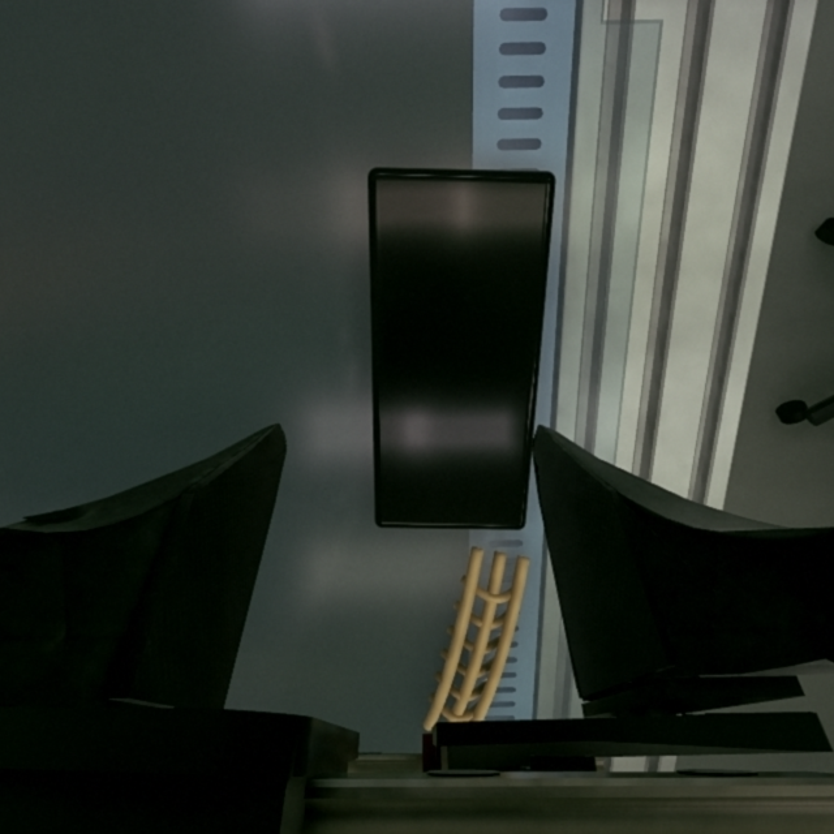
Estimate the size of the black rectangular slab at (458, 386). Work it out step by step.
True span ~ 15.4 cm
Opposite edges: (456, 529), (462, 169)
Apparent span = sqrt((462 - 456)**2 + (529 - 169)**2) = 360 px
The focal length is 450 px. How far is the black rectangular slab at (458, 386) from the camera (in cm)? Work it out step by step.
Distance = focal length * true span / apparent span = 450 * 15.4 / 360 = 19.2 cm
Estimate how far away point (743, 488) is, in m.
1.065
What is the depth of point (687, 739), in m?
0.068
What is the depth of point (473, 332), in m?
0.190
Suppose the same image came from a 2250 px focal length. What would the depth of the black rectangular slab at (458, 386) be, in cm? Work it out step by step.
Distance = focal length * true span / apparent span = 2250 * 15.4 / 360 = 96.2 cm
